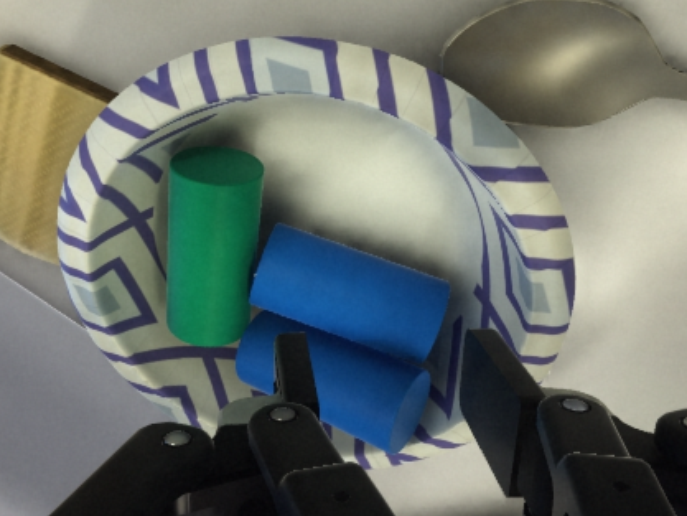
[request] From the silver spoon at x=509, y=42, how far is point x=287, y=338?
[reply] 9.9 cm
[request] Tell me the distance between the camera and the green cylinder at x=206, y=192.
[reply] 20.0 cm
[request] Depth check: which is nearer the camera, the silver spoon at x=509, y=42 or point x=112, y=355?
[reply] the silver spoon at x=509, y=42
